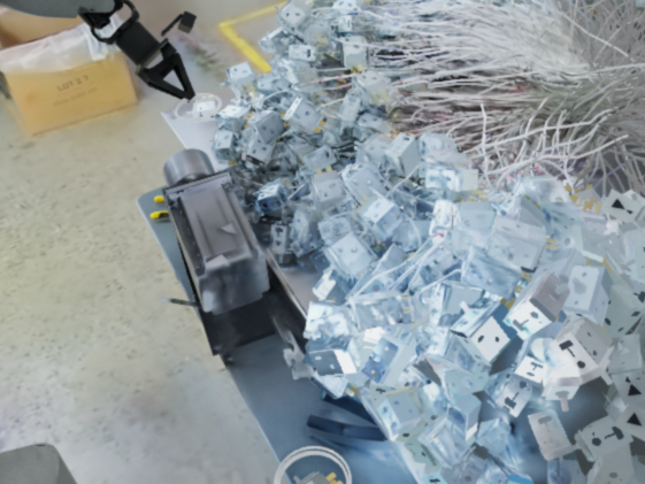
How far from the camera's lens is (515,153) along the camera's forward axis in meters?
1.019

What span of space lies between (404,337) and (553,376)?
0.721 ft

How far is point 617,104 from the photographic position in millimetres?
1069

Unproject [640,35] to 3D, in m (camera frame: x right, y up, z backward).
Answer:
(0.492, 0.320, -1.190)

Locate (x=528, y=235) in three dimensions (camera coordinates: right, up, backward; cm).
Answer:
(16.3, 0.6, -61.0)

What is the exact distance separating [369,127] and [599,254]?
18.15 inches

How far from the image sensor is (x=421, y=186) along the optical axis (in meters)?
0.905

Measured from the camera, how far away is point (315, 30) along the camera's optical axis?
1.102m

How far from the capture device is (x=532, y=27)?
1.186m

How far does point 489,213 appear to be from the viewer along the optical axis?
0.670 m

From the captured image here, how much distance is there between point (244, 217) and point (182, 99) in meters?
0.474

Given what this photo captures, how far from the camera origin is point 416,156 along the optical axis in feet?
3.046

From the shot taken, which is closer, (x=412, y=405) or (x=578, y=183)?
(x=412, y=405)

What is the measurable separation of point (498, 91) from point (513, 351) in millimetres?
630

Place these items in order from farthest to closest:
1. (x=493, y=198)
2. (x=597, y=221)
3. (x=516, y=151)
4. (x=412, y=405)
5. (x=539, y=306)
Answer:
(x=516, y=151) > (x=493, y=198) > (x=412, y=405) > (x=597, y=221) > (x=539, y=306)

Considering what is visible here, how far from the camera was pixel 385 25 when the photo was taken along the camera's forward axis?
1.163 metres

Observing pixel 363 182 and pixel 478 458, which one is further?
pixel 363 182
